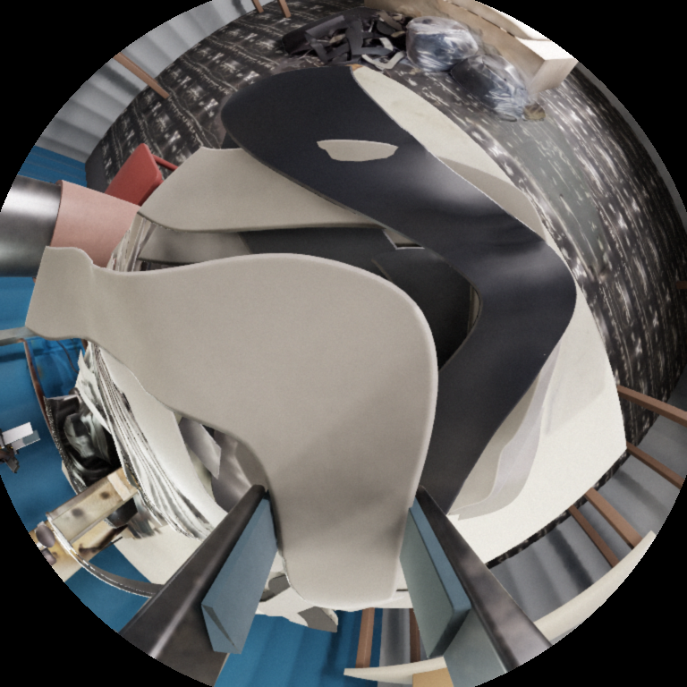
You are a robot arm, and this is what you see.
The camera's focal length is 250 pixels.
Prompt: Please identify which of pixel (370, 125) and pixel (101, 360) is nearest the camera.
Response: pixel (370, 125)

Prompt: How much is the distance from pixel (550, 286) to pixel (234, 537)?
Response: 129 millimetres

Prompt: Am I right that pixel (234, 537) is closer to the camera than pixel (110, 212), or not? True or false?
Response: true

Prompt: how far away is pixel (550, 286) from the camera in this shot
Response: 76 millimetres

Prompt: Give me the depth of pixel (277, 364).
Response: 54 millimetres

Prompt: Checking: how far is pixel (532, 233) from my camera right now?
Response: 78 millimetres

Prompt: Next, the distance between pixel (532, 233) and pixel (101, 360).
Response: 320 millimetres

